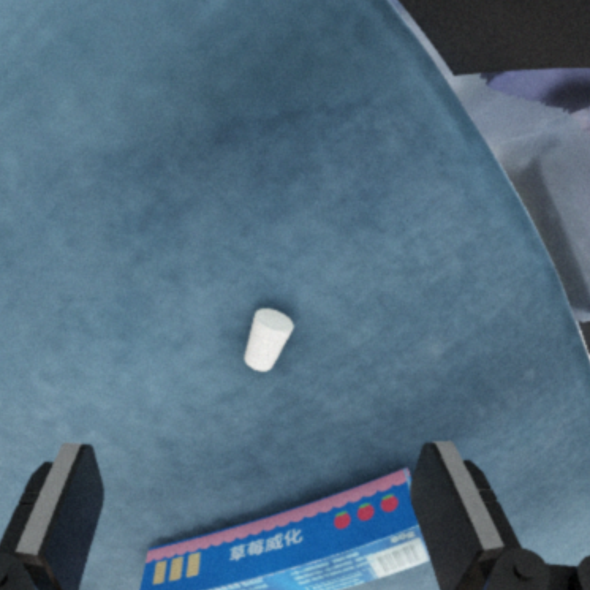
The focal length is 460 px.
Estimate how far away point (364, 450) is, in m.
0.28
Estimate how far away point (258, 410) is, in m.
0.26
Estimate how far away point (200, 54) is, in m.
0.17
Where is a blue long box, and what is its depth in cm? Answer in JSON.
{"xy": [239, 574], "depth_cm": 27.2}
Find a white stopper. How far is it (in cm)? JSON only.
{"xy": [266, 353], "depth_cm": 22.4}
